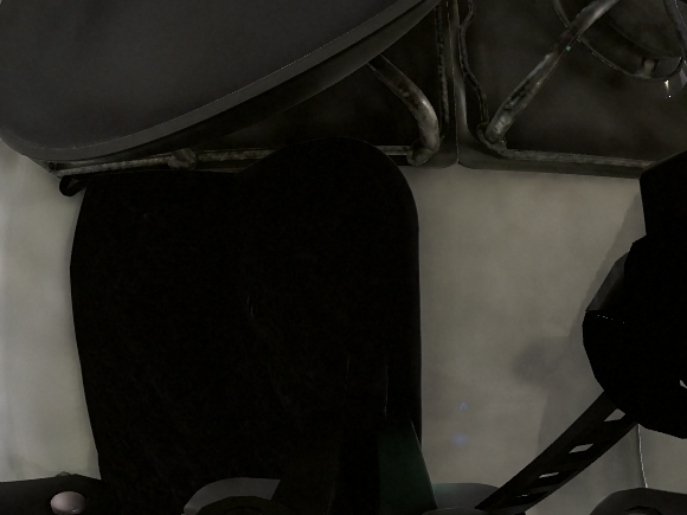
The side-to-side move that centers the gripper on the grate seen at (428, 140) is 2.0 cm to the right.
The in-plane displacement between the gripper axis and the stove grate seen at (500, 122) amounts to 4.5 cm to the right and 9.1 cm up.
In the camera picture, the vertical way to aim at the grate seen at (428, 140) is up.
